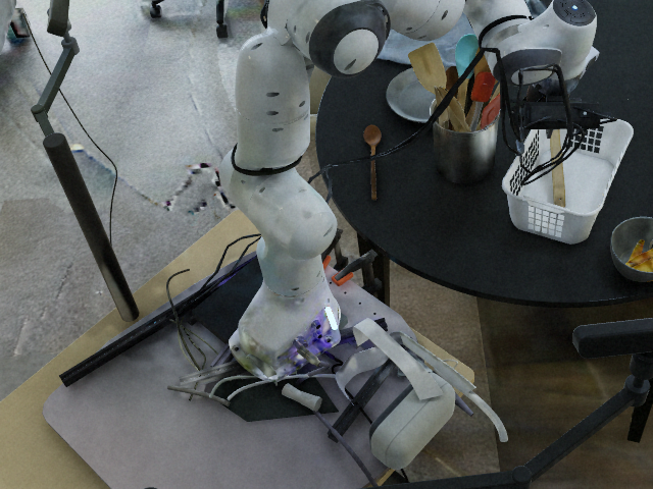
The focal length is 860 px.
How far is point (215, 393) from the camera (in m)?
1.617
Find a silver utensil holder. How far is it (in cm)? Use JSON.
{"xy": [459, 154], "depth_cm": 179.9}
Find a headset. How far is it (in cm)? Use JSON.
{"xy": [419, 399], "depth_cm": 144.6}
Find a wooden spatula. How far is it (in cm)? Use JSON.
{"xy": [425, 57], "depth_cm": 178.2}
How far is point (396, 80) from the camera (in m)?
2.078
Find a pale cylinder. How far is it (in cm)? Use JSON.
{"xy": [310, 402], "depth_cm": 155.5}
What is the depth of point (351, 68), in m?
1.163
